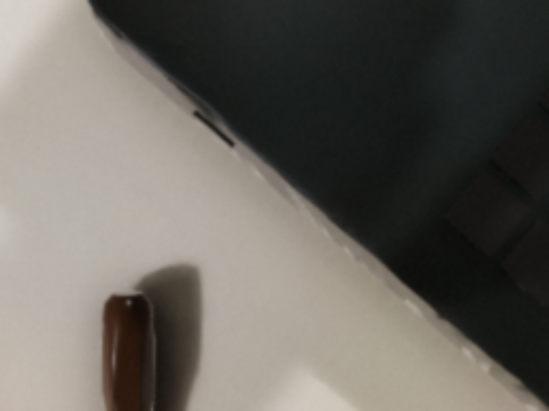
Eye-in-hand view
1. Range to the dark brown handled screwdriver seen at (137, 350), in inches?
5.4 inches
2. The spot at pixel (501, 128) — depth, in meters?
0.139 meters
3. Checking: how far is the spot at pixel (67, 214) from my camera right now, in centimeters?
15.1 centimeters
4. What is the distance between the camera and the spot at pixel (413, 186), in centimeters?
13.4 centimeters
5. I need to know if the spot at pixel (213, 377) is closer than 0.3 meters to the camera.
Yes
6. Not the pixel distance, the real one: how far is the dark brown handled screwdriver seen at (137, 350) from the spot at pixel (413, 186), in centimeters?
8.2 centimeters
